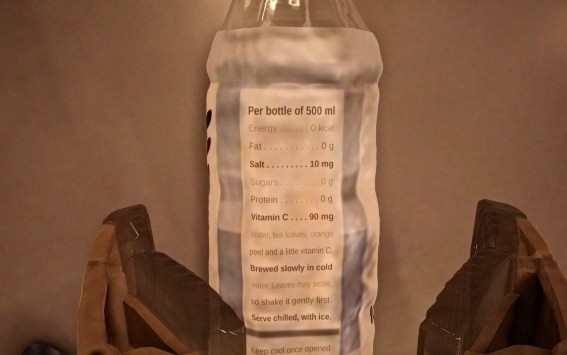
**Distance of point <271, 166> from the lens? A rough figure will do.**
18 centimeters.

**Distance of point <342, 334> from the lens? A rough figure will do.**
19 centimeters.

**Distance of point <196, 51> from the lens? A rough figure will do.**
23 centimeters.

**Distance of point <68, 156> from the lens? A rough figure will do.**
22 centimeters.

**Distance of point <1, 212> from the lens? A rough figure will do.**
22 centimeters.

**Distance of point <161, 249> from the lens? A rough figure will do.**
24 centimeters.

